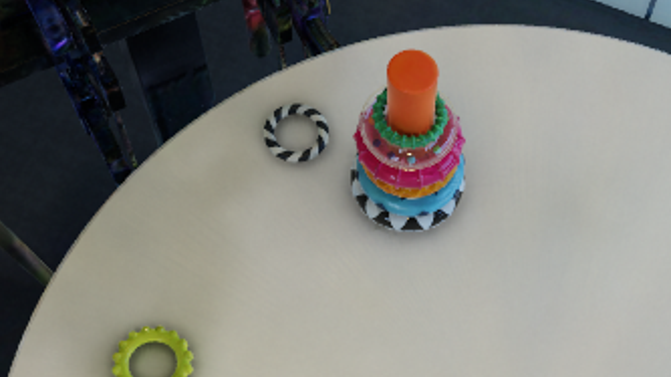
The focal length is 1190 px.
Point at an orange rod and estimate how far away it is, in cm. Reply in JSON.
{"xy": [418, 83], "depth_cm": 93.2}
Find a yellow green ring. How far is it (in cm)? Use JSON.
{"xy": [180, 343], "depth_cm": 103.3}
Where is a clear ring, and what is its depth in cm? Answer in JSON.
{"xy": [395, 154], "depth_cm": 99.1}
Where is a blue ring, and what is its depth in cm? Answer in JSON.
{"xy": [397, 202], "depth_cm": 105.4}
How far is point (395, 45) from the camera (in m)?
1.16
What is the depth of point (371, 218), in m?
1.09
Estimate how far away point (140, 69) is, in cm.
136.3
